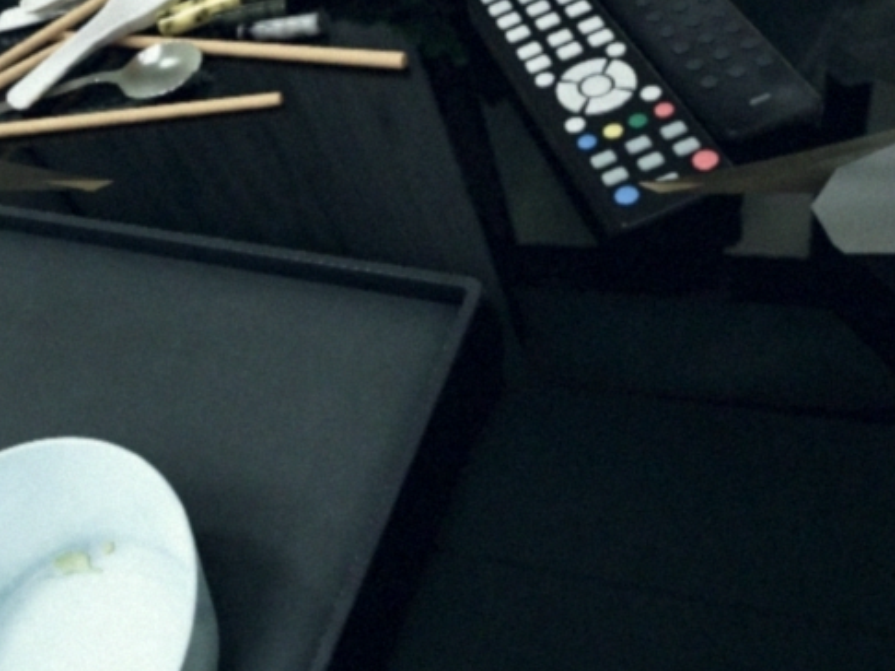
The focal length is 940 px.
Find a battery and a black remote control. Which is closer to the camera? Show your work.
Battery: at (299, 30), depth: about 47.0 cm
Black remote control: at (573, 35), depth: about 39.1 cm
Comparison: 39.1 < 47.0
Closer to the camera: black remote control
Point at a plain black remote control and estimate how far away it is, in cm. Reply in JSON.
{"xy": [687, 59], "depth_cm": 37.0}
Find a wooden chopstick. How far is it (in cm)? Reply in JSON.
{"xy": [234, 48], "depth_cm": 47.6}
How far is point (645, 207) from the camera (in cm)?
32.5
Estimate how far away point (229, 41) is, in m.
0.49
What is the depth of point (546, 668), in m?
0.26
